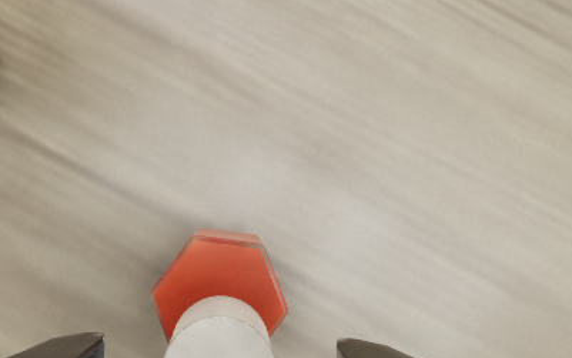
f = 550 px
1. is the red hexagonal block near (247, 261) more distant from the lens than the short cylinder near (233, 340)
yep
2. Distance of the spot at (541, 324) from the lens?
It's about 8.7 inches away.
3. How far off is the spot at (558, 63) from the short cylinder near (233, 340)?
They're about 6.7 inches apart.
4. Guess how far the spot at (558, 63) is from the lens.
About 8.9 inches from the camera.
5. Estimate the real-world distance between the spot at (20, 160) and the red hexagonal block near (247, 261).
They're about 3.9 inches apart.
